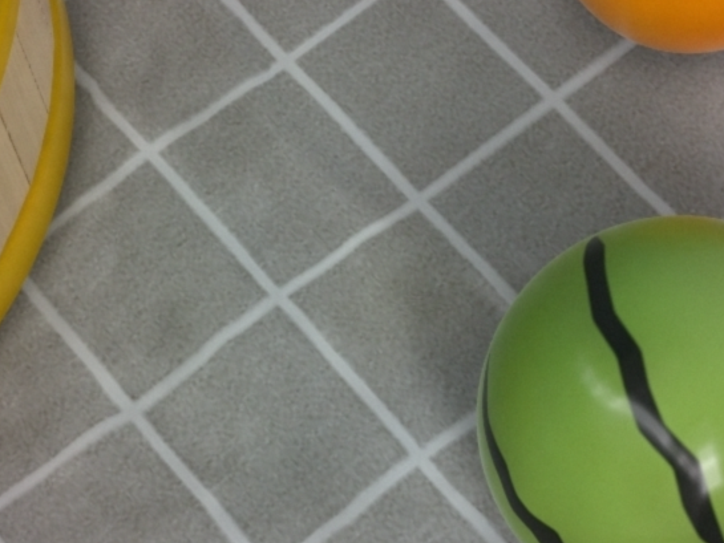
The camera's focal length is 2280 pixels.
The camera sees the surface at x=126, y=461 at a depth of 46.7 centimeters.
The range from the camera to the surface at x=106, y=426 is 47.1 centimeters.
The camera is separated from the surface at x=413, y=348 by 47.3 centimeters.
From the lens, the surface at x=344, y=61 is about 50.9 centimeters away.
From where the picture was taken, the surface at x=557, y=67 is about 50.4 centimeters away.
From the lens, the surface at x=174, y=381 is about 47.5 centimeters away.
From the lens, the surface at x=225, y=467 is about 46.4 centimeters away.
